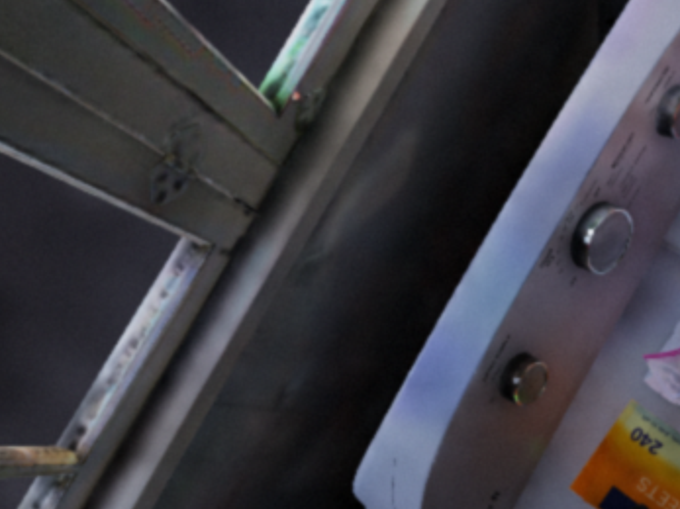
Question: Estimate the distance from the camera to the dryer knob @ (526, 380). I need it in inches. No need to be exact.
Answer: Around 35 inches

Question: Ranking the surface at (394, 435) and the surface at (404, 345) by distance from the camera, which comes out farther?
Answer: The surface at (404, 345)

Question: Give me the range from the camera to the surface at (610, 112). I need it in inches. No need to be exact.
Answer: Around 35 inches

Question: The surface at (633, 102) — depth? I need it in inches. No need to be exact.
Answer: Around 35 inches

Question: If I'm looking through this camera, how far away is the surface at (243, 171)? I need it in inches. No need to be exact.
Answer: Around 35 inches

